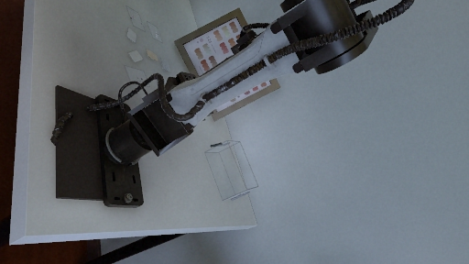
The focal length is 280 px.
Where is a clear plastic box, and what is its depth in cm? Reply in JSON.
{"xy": [225, 170], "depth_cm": 70.9}
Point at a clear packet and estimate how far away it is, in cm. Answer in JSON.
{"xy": [150, 26], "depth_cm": 79.4}
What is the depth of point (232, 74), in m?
0.359
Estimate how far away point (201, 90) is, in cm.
38.5
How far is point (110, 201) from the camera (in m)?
0.414
